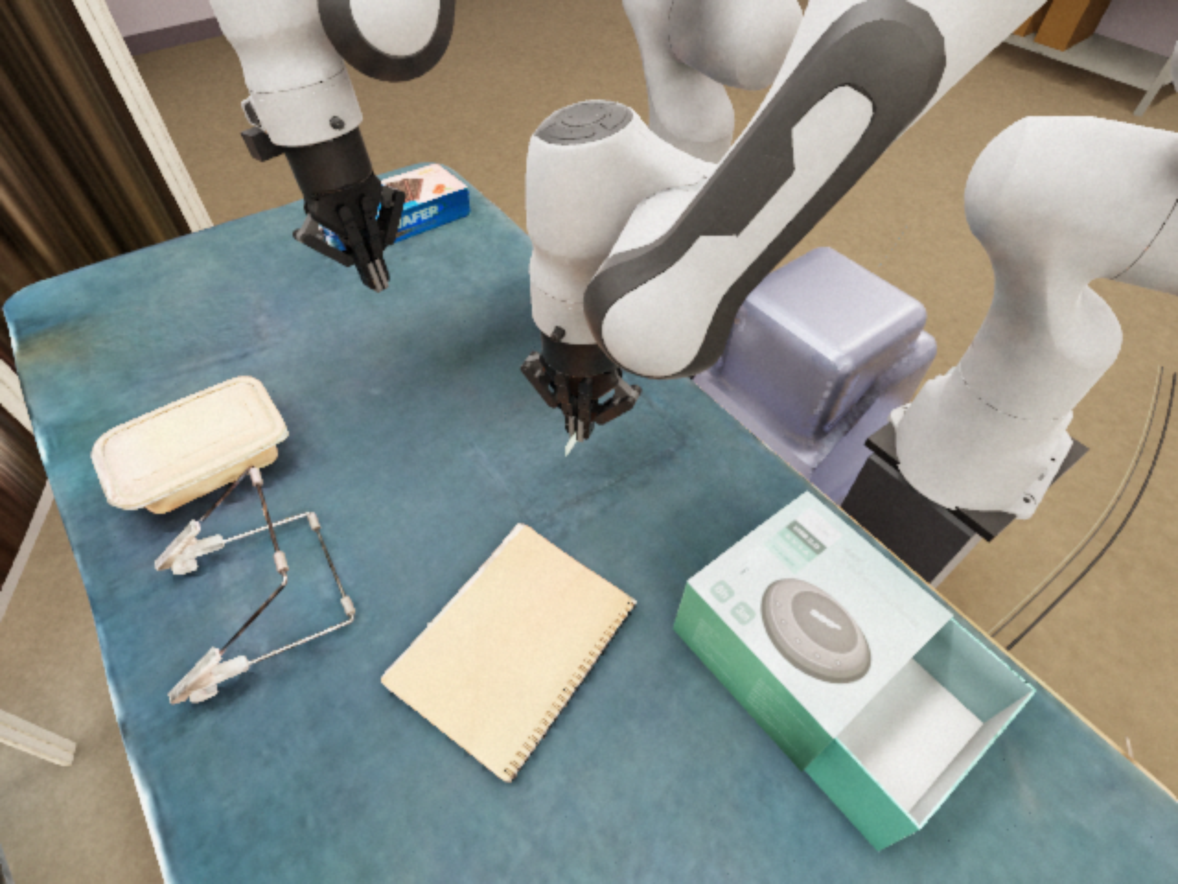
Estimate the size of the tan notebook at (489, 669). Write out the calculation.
Actual span ≈ 20.4 cm
Endpoints: (445, 732), (570, 556)
Apparent span = √((570 - 445)² + (732 - 556)²) = 216 px
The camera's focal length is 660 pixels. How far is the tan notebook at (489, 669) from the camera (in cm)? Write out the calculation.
Distance from the camera = focal length × actual span / apparent span = 660 × 20.4 / 216 = 62.3 cm
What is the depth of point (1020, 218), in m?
0.52
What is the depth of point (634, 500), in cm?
75.1
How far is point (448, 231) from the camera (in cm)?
107.1
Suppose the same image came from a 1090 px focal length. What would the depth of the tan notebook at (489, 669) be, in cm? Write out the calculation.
Distance from the camera = focal length × actual span / apparent span = 1090 × 20.4 / 216 = 102.9 cm
